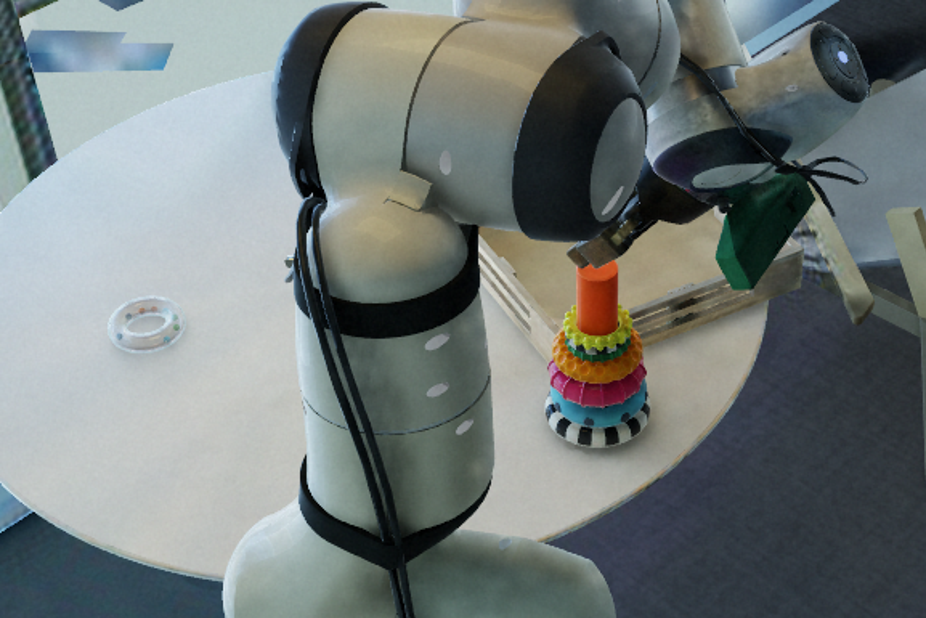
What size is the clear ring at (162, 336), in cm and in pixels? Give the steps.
True size ~ 8.3 cm
Edges: (107, 324), (185, 324)
Size in the image = 185 - 107 = 78 px
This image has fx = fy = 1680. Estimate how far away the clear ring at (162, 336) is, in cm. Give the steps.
Depth = focal length * true size / size in the image = 1680 * 8.3 / 78 = 178.8 cm
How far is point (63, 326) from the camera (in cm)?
183.6
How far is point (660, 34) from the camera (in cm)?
103.5
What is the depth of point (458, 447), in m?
0.947
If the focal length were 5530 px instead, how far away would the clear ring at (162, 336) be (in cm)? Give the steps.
Depth = focal length * true size / size in the image = 5530 * 8.3 / 78 = 588.4 cm
